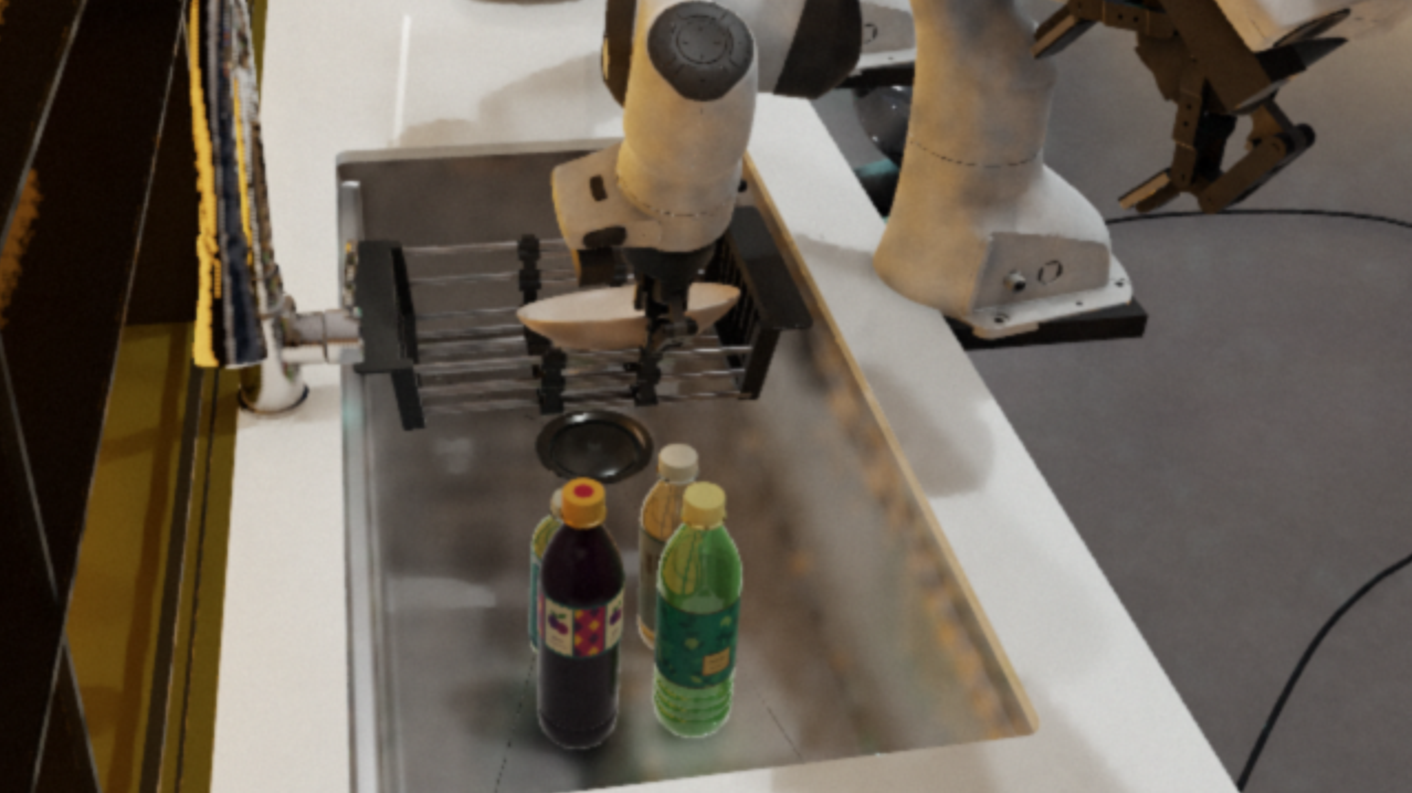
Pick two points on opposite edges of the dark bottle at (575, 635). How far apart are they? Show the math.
Real size ~ 5.9 cm
Opposite edges: (539, 635), (620, 635)
Size in pixels = 620 - 539 = 81 px
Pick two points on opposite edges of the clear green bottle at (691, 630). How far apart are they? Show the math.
Real size ~ 6.1 cm
Opposite edges: (656, 629), (738, 632)
Size in pixels = sqrt((738 - 656)**2 + (632 - 629)**2) = 82 px
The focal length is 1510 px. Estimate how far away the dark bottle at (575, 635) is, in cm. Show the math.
Distance from the camera = focal length * real size / size in pixels = 1510 * 5.9 / 81 = 110.0 cm
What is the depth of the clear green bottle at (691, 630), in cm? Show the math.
Distance from the camera = focal length * real size / size in pixels = 1510 * 6.1 / 82 = 112.3 cm
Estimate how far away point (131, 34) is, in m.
1.02
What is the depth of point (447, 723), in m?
1.17
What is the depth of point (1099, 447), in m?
2.45
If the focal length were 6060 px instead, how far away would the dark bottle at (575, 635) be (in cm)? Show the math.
Distance from the camera = focal length * real size / size in pixels = 6060 * 5.9 / 81 = 441.4 cm
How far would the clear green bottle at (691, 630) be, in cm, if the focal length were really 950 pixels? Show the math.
Distance from the camera = focal length * real size / size in pixels = 950 * 6.1 / 82 = 70.7 cm
